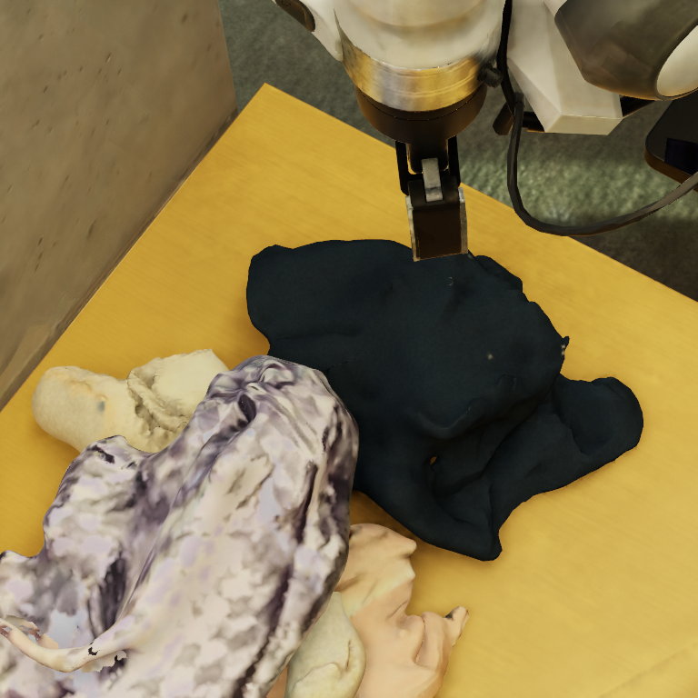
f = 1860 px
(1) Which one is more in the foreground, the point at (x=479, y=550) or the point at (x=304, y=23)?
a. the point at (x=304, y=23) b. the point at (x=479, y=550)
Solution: a
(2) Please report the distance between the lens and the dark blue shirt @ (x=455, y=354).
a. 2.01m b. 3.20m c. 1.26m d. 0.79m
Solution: c
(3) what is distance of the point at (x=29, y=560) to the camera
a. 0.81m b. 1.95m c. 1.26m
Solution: c
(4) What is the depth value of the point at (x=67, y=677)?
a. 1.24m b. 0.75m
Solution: a
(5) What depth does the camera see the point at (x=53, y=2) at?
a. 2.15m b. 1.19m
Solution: b
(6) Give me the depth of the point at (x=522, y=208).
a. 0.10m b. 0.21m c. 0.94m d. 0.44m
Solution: c
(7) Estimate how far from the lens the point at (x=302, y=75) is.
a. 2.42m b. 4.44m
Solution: a
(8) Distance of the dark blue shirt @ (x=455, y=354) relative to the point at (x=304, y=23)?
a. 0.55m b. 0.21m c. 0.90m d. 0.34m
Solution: d
